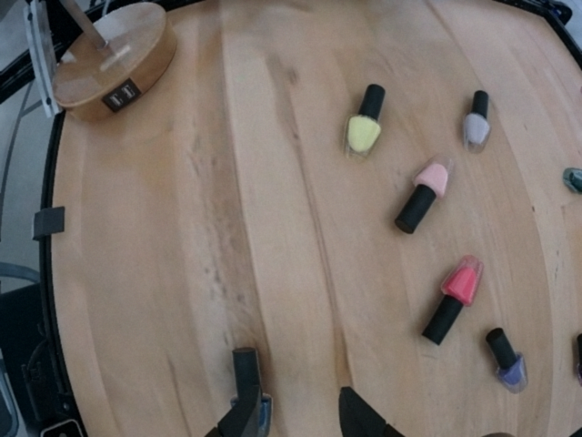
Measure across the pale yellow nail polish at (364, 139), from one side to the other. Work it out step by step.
Real size ≈ 2.4 cm
Edge pixels: (343, 135), (378, 143)
Apparent size = √((378 - 343)² + (143 - 135)²) = 36 px
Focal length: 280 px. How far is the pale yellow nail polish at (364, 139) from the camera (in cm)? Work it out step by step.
Depth = focal length × real size / apparent size = 280 × 2.4 / 36 = 18.7 cm
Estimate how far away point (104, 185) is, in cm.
18.7
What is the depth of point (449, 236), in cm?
17.1
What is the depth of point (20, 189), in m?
1.119
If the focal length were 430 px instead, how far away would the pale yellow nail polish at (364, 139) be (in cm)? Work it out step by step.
Depth = focal length × real size / apparent size = 430 × 2.4 / 36 = 28.7 cm
